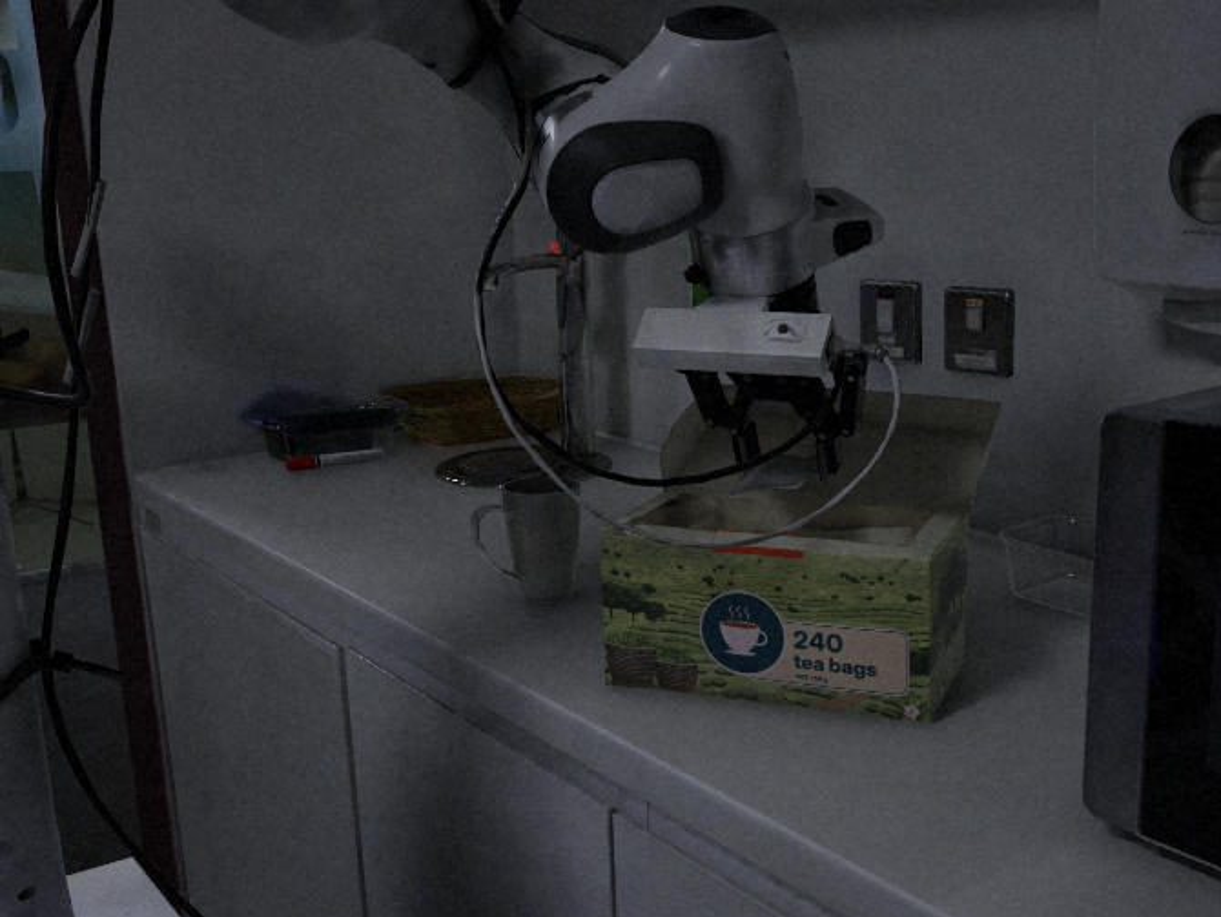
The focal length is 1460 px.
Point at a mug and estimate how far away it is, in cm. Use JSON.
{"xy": [545, 560], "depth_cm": 128.9}
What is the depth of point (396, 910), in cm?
140.2
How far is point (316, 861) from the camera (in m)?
1.553
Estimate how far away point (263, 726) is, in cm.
161.2
